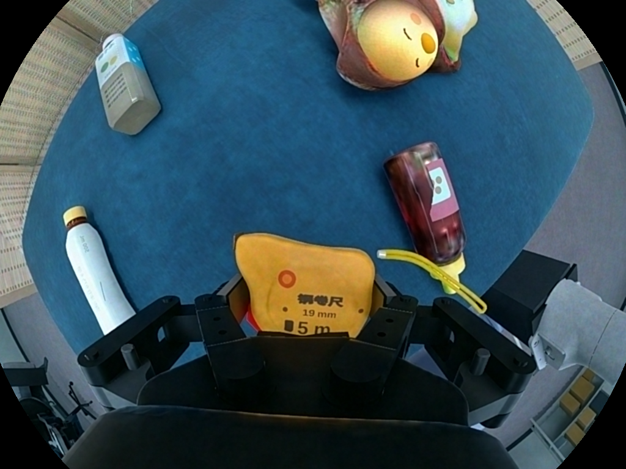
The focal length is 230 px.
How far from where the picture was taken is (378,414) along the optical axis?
1.47 inches

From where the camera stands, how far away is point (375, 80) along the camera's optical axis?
0.574ft

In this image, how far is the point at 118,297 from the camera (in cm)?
23.9

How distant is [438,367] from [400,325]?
43.7cm

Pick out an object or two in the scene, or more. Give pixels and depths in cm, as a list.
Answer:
- dark red bottle (429, 179): 18.1 cm
- square bottle (136, 102): 18.2 cm

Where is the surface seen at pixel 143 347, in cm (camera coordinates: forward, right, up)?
(6.0, -5.9, -4.0)

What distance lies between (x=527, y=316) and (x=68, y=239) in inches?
30.38

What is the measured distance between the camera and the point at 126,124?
0.657 ft

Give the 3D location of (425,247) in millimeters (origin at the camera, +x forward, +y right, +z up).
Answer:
(205, 107, -12)

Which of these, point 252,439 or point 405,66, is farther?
point 405,66

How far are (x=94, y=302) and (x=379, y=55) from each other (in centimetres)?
42.8

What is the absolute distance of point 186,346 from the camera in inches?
3.51

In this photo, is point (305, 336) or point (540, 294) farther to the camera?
point (540, 294)

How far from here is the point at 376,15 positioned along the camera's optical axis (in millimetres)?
118

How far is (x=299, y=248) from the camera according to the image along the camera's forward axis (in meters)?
0.12

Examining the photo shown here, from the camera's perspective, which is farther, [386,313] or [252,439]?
[386,313]

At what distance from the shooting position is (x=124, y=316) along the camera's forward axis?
0.23 meters
